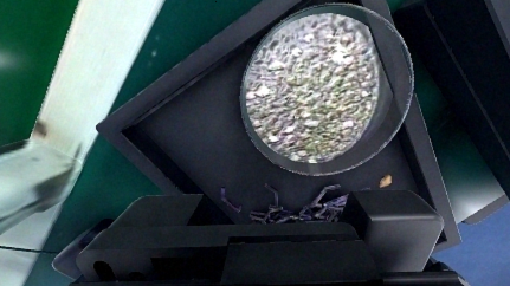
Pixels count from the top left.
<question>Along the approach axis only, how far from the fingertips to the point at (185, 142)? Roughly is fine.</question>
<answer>0.04 metres</answer>
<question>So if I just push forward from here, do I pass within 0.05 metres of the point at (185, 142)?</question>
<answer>no</answer>
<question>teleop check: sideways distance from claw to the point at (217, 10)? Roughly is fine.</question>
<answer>0.04 metres to the left</answer>
